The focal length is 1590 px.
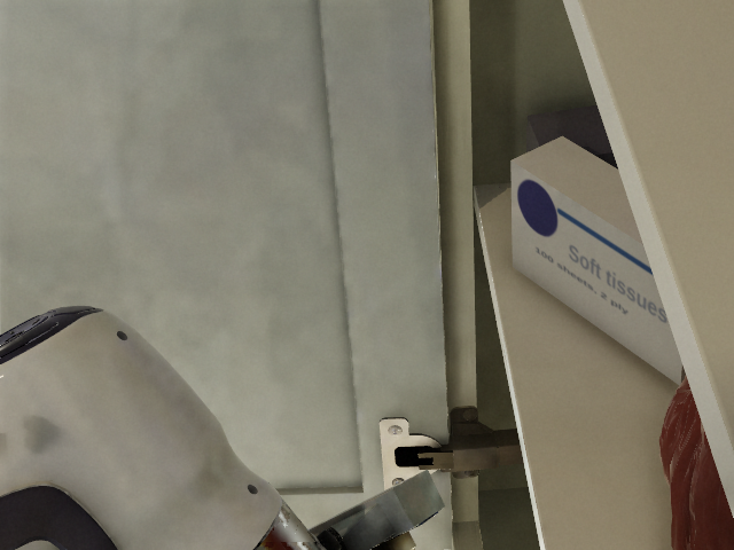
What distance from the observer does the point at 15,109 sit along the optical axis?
33.80 inches

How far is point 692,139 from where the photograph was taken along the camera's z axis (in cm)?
42.2

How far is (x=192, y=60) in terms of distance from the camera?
83.7 cm

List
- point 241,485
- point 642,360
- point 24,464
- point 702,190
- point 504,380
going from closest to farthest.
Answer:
1. point 702,190
2. point 24,464
3. point 241,485
4. point 642,360
5. point 504,380

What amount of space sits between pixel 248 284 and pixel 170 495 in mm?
288

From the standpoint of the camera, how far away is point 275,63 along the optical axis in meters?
0.838

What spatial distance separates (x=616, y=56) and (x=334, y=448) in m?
0.584

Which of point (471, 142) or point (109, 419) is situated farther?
point (471, 142)

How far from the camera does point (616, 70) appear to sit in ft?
1.483

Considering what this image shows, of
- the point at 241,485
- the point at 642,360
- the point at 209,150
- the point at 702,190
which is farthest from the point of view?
the point at 209,150

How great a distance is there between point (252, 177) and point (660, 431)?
272 mm

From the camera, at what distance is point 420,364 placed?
0.955m

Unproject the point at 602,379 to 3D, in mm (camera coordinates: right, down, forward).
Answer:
(116, 52, 784)

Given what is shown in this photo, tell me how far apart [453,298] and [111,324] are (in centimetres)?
31.4

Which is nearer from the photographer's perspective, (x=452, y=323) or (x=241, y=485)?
(x=241, y=485)

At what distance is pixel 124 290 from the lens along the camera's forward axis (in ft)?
3.062

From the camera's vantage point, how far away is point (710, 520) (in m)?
0.650

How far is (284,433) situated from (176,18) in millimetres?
297

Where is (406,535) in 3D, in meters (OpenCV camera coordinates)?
(0.019, 0.125, 0.761)

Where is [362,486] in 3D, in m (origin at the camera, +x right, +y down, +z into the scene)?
(-0.003, 0.137, 1.028)

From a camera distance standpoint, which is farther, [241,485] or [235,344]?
[235,344]

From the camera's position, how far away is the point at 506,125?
89.9cm

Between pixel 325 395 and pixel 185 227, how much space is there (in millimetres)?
149
